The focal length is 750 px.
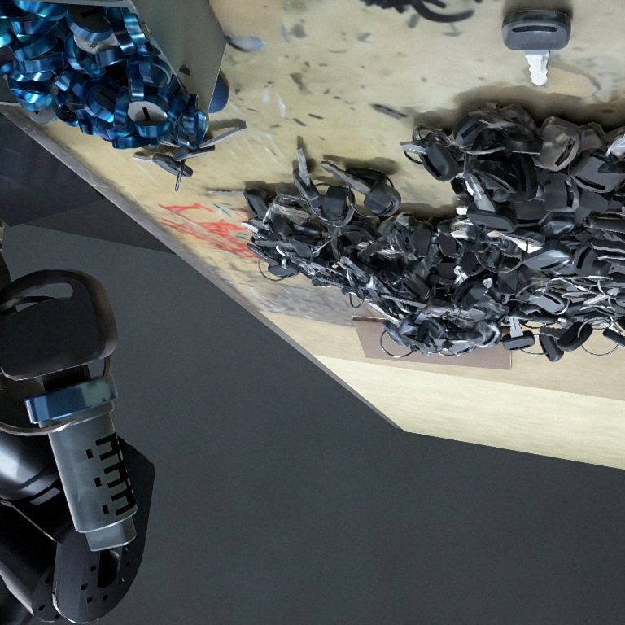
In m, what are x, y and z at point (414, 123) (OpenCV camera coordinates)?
(0.053, -0.097, 0.383)

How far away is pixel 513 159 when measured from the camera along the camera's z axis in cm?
35.4

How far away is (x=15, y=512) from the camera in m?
0.540

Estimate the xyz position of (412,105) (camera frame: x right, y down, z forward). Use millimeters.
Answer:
(49, -102, 367)

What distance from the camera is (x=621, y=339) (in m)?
0.507

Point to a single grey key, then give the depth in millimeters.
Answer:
(547, 35), 283 millimeters

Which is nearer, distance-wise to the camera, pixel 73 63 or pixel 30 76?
pixel 73 63

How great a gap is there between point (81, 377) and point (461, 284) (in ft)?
1.259

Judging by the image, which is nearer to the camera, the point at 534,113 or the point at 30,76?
the point at 30,76

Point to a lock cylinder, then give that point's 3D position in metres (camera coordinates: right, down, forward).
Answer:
[94,474], at (-0.042, 0.031, 0.144)

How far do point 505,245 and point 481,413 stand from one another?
95.0cm

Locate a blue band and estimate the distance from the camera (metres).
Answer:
[76,395], 0.141 metres

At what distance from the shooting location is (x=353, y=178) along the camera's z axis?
0.441 metres

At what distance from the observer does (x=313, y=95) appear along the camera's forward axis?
0.377 meters

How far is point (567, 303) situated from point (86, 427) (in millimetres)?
421

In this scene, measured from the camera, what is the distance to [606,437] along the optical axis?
52.16 inches

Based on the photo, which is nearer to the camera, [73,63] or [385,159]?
[73,63]

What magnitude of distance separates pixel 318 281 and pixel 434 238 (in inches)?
5.97

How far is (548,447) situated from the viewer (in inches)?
64.83

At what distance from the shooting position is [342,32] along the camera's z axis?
320mm
